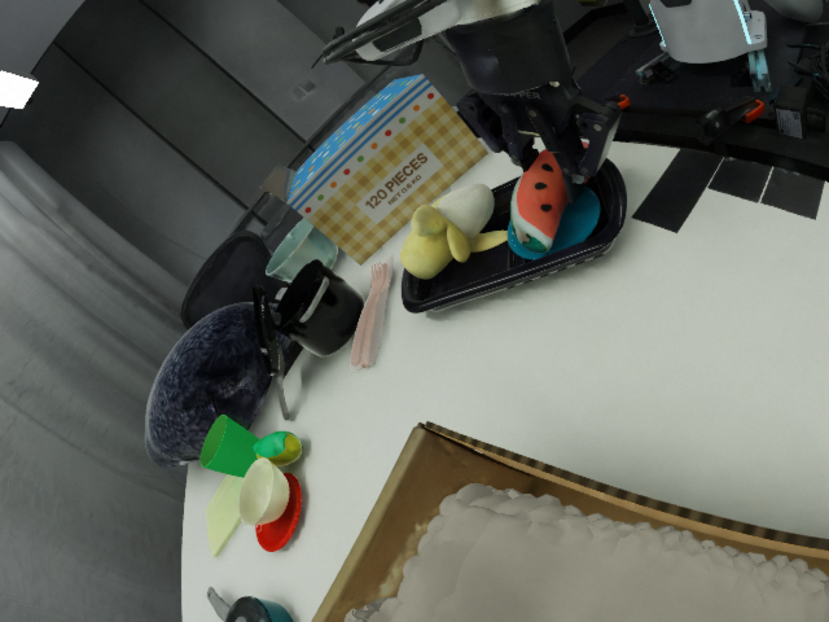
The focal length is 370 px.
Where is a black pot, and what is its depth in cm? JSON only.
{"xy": [316, 316], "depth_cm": 43.9}
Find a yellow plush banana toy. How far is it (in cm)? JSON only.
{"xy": [463, 227], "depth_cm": 37.5}
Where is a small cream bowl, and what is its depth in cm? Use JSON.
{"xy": [258, 482], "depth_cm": 38.2}
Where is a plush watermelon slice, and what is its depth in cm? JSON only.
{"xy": [544, 201], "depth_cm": 27.9}
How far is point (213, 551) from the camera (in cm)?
39.4
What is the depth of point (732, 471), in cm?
12.9
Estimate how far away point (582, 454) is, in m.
0.201
